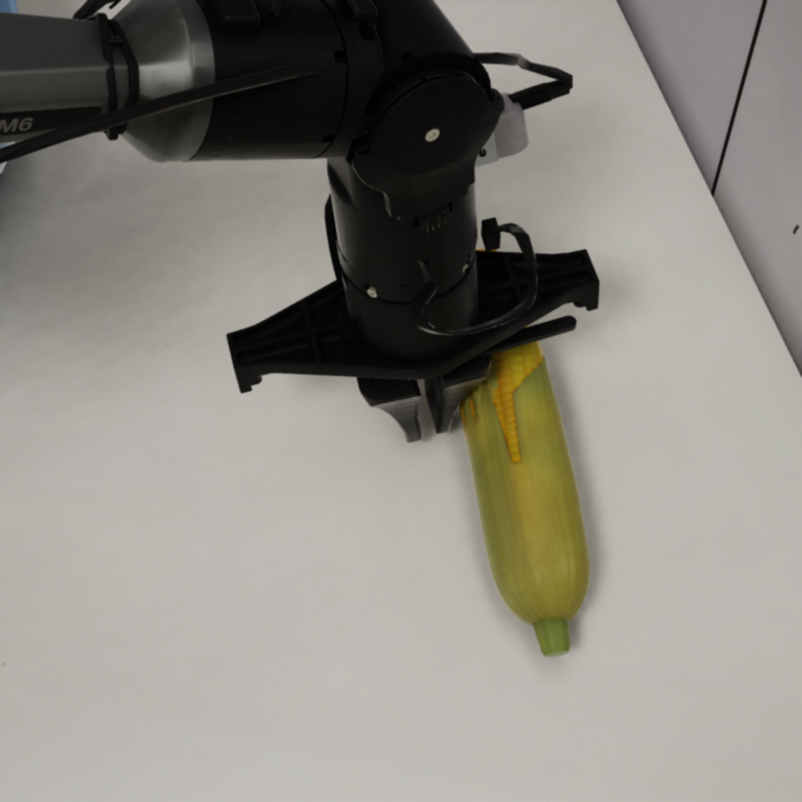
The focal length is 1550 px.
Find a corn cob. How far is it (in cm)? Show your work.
Location: (544, 501)
Edges: (478, 512), (578, 492)
Size in pixels = sqrt((578 - 478)^2 + (512 - 492)^2) = 102 px
True size ≈ 4.7 cm
Depth = focal length * true size / size in pixels = 1550 * 4.7 / 102 = 71.4 cm
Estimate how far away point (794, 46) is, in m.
0.69
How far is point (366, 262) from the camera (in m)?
0.61
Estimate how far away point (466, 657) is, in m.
0.72
